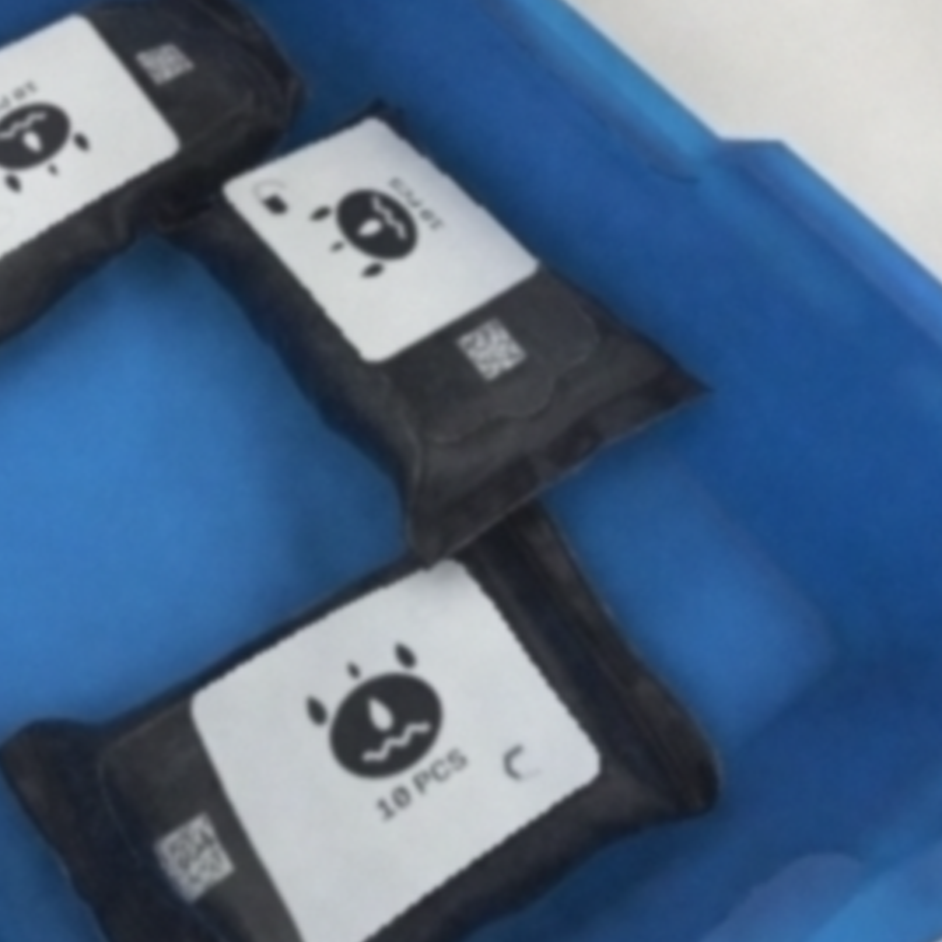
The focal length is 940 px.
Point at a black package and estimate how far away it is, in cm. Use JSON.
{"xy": [456, 313], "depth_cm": 22.1}
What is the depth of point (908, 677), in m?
0.18
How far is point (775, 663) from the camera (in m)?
0.22
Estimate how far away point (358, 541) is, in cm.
23.3
